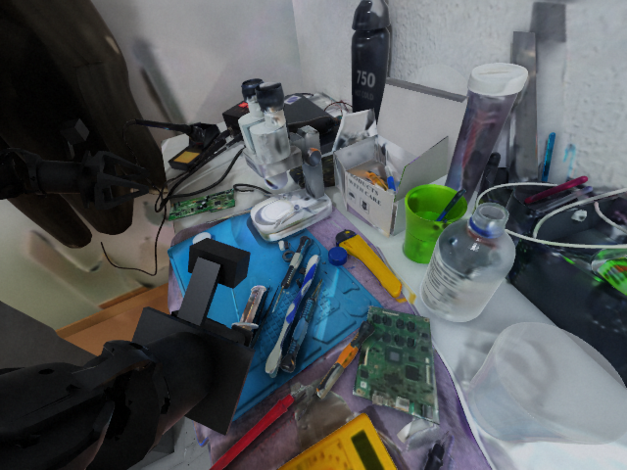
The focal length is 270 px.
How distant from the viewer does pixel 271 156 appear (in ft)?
1.239

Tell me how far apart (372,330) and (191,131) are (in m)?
0.665

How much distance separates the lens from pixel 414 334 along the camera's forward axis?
1.086 feet

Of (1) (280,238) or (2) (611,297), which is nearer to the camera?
(2) (611,297)

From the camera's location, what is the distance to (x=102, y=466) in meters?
0.144

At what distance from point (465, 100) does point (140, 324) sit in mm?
464

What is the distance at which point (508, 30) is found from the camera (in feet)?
1.200

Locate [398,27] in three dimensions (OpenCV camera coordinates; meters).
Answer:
(0.169, -0.413, 0.531)

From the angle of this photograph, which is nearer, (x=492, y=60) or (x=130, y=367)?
(x=130, y=367)

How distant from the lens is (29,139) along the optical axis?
63.4 cm

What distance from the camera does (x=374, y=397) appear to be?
0.943ft

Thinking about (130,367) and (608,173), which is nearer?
(130,367)

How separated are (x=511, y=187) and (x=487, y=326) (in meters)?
0.222

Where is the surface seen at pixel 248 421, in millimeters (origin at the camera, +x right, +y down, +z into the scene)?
(-72, 206, 294)

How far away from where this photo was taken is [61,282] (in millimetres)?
1119

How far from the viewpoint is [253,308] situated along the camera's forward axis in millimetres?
370

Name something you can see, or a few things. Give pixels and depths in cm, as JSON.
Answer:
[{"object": "open cardboard box", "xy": [406, 146], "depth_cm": 48.3}, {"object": "white stereo microscope", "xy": [269, 148], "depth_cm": 36.9}, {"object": "clear drinking cup", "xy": [554, 394], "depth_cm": 23.9}, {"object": "clear bottle", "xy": [489, 257], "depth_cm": 26.1}]

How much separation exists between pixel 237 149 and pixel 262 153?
41.4 cm
